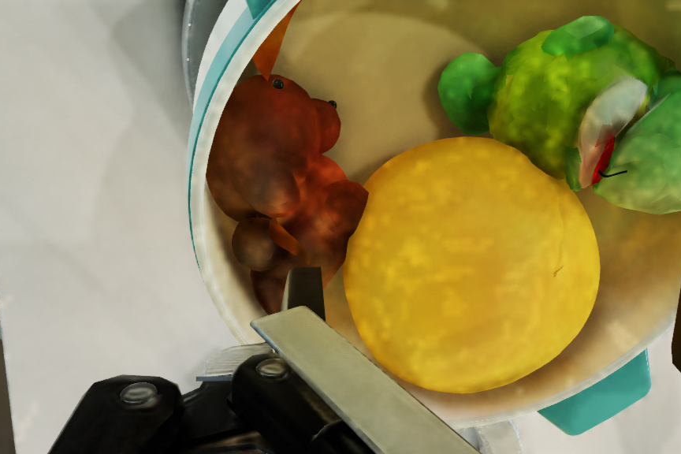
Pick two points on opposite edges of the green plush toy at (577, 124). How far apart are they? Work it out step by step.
Actual size ~ 3.7 cm
Endpoints: (551, 176), (628, 30)
Size in pixels = sqrt((628 - 551)**2 + (176 - 30)**2) = 165 px
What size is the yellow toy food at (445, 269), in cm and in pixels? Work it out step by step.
Actual size ~ 6.0 cm
Endpoints: (346, 296), (593, 229)
Size in pixels = sqrt((593 - 346)**2 + (296 - 229)**2) = 256 px
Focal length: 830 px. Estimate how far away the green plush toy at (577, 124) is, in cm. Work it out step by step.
Depth = focal length * actual size / size in pixels = 830 * 3.7 / 165 = 18.6 cm
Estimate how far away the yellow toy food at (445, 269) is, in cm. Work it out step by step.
Depth = focal length * actual size / size in pixels = 830 * 6.0 / 256 = 19.5 cm
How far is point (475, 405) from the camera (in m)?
0.208
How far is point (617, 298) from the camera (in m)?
0.214
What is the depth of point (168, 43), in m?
0.237
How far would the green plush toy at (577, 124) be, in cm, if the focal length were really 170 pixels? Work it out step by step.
Depth = focal length * actual size / size in pixels = 170 * 3.7 / 165 = 3.8 cm
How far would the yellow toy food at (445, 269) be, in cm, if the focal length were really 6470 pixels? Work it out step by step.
Depth = focal length * actual size / size in pixels = 6470 * 6.0 / 256 = 151.6 cm
